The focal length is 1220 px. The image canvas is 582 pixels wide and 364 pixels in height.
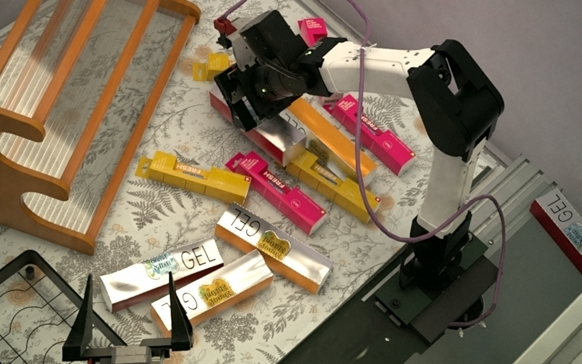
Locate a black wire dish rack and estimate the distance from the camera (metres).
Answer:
(17,264), 1.766 metres

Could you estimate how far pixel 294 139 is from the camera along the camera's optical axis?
1916mm

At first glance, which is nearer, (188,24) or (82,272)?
(82,272)

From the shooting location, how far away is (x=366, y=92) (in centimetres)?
207.9

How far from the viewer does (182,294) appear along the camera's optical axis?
5.866 feet

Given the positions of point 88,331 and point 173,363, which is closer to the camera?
point 88,331

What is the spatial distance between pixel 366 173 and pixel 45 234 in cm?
50.9

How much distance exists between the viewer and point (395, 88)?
5.320 ft

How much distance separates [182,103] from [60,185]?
0.37 metres

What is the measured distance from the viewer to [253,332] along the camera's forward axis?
5.962 feet

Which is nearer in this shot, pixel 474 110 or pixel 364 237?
pixel 474 110

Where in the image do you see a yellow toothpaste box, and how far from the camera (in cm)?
(177, 173), 189.7 cm

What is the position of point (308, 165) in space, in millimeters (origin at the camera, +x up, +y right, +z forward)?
(26, 29, 1942)

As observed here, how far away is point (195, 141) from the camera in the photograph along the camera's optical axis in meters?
1.97

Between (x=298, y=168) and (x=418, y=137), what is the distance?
9.24 inches

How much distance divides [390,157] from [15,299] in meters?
0.64

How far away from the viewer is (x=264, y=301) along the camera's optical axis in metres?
1.85

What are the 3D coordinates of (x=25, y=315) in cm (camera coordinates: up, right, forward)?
(-19.5, -38.7, 177.2)

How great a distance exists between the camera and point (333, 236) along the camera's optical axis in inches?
75.74

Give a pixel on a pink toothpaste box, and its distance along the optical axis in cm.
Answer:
(389, 146), 198.8 cm
